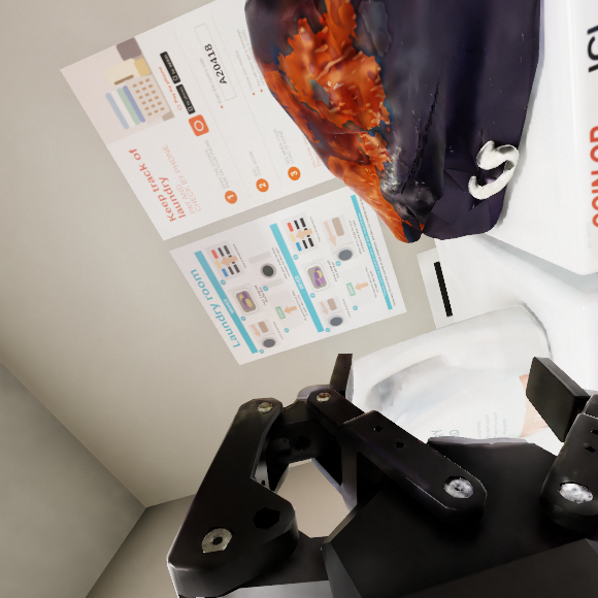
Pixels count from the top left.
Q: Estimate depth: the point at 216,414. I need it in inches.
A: Somewhere near 51.3 inches.
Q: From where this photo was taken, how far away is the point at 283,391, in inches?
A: Roughly 47.8 inches from the viewpoint.
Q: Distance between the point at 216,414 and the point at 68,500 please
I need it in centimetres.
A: Estimated: 57.3 centimetres.
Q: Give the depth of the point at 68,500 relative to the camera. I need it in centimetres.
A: Roughly 132.8 centimetres.
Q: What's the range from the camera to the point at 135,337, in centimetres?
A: It's roughly 125.3 centimetres from the lens.
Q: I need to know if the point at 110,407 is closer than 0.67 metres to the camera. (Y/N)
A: N
